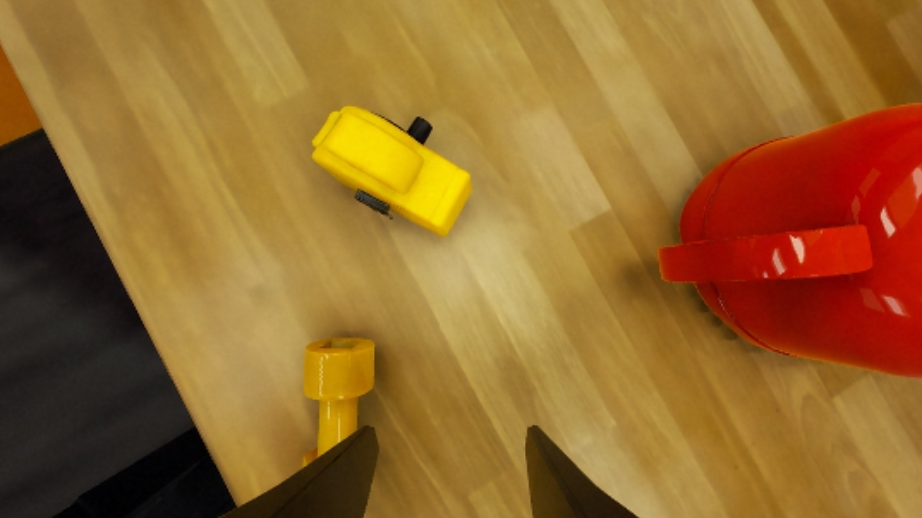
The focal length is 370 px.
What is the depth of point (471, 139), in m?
0.19
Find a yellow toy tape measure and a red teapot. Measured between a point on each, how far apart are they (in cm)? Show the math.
Yellow toy tape measure: pixel (375, 177), depth ≈ 13.8 cm
Red teapot: pixel (917, 210), depth ≈ 11.5 cm
Offset across the image ≈ 17.5 cm
Depth offset = 13.8 - 11.5 = 2.3 cm
Straight-line distance = √(offset across the image² + depth offset²) = √(17.5² + 2.3²) = 17.7 cm
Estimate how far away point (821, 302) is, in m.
0.13
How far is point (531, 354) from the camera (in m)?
0.19
